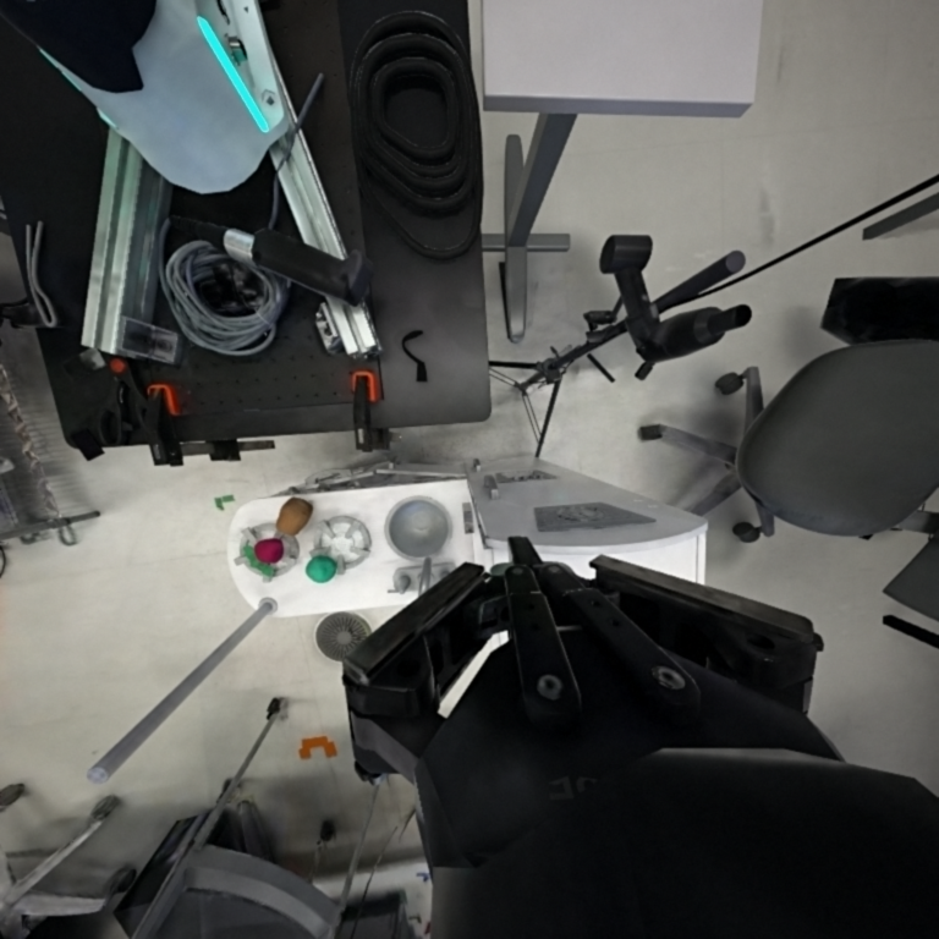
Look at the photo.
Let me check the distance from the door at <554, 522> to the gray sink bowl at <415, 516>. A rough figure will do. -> 49 centimetres
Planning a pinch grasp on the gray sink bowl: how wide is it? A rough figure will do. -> 16 centimetres
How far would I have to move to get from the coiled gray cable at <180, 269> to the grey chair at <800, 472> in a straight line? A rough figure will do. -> 122 centimetres
